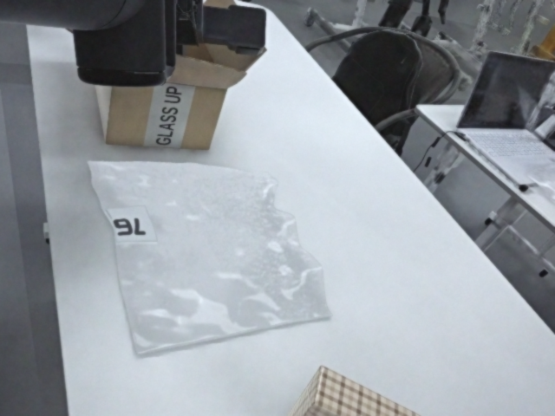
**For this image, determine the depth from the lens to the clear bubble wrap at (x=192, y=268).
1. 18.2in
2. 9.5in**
1. 18.2in

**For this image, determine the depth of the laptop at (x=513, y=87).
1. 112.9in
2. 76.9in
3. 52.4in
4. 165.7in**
3. 52.4in

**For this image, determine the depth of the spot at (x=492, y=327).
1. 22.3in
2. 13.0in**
1. 22.3in

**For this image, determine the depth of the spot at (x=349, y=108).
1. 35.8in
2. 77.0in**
1. 35.8in

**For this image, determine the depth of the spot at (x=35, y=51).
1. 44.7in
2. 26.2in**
2. 26.2in

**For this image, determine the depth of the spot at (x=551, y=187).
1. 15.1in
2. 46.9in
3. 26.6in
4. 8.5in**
2. 46.9in

